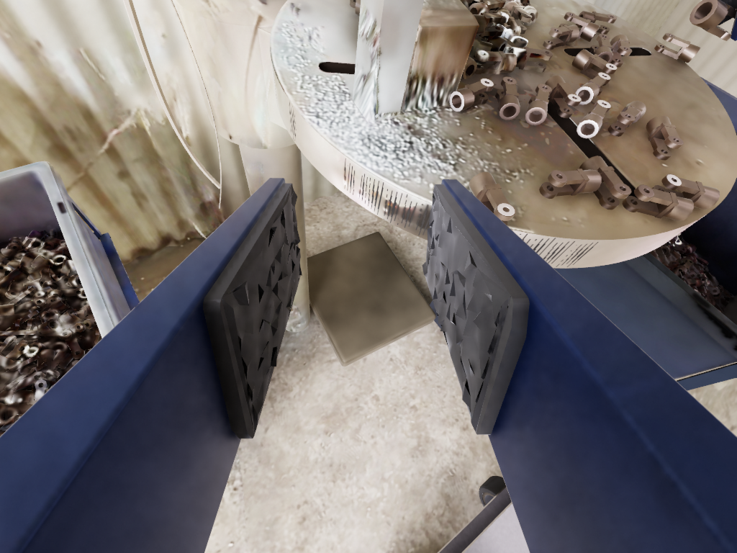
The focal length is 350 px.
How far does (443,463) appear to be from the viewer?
914 mm

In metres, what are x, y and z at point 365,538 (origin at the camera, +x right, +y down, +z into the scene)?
(-0.008, 0.611, 0.812)

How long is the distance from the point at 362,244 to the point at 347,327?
30.9 cm

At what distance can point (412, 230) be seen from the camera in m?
0.219

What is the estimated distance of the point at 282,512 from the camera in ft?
2.687

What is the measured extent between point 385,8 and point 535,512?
0.684 ft

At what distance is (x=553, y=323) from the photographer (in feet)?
0.119

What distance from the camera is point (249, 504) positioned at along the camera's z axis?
819mm

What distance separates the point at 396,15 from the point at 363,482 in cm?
94.7

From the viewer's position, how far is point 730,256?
57.7 cm

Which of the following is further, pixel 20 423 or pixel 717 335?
pixel 717 335

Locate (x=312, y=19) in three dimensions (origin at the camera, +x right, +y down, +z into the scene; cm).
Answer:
(-4.6, -21.1, 28.7)

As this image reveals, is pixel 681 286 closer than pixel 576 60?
No

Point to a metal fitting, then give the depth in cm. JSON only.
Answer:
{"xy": [709, 15], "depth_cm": 19.9}

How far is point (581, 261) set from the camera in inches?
8.50

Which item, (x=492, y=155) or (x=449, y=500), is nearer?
(x=492, y=155)

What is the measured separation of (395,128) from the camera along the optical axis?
0.226 m

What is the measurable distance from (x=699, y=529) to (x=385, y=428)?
39.43 inches
